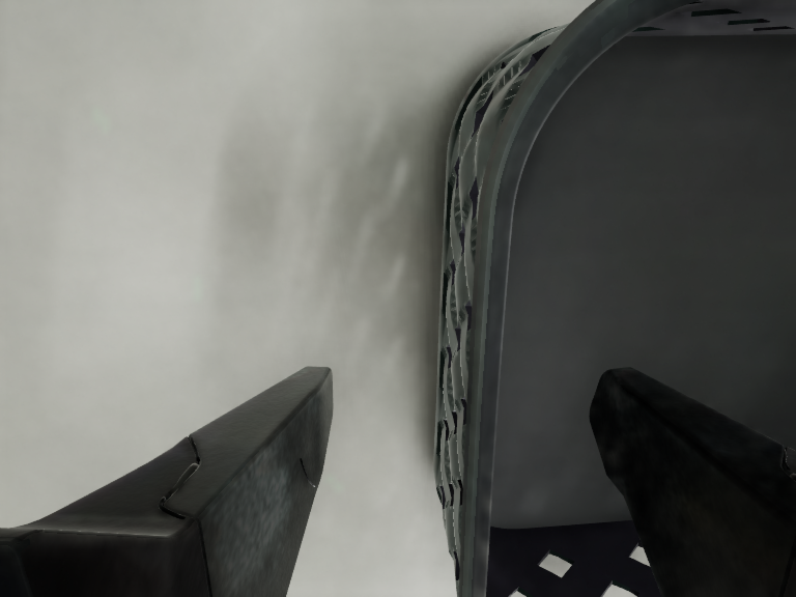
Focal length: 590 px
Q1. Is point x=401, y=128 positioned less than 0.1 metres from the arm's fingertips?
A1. yep

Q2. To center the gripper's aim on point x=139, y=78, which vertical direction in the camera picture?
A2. up

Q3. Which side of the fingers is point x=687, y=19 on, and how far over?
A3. 0.032 metres right

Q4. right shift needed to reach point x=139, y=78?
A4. nope

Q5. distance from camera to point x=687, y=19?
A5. 0.091 metres

